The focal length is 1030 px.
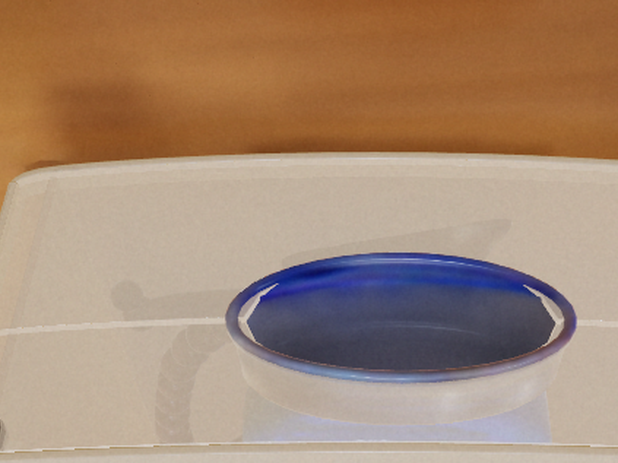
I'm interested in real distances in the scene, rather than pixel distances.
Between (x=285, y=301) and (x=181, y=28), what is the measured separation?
0.144 feet

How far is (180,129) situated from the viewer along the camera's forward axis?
17.5 cm

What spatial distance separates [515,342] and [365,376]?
0.104ft

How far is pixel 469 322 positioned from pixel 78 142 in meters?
0.072

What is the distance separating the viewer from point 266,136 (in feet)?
0.574

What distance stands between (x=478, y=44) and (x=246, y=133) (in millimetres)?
42

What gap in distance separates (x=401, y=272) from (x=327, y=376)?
0.87 inches

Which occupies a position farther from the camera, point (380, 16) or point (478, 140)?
point (478, 140)

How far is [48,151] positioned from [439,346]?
74mm

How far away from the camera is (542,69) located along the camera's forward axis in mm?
159

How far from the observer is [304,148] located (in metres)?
0.177

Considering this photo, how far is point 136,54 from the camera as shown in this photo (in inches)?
6.36

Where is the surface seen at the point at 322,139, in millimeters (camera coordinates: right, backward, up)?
(2, -175, 16)

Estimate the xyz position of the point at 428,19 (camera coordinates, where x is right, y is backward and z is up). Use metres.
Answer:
(0.018, -0.153, 0.031)

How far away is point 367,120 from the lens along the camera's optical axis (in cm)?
17.1

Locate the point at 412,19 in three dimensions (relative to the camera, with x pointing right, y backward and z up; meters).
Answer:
(0.015, -0.153, 0.031)

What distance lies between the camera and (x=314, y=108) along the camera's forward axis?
169 mm

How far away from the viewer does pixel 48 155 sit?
18.2cm

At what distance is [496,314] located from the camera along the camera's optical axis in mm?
161
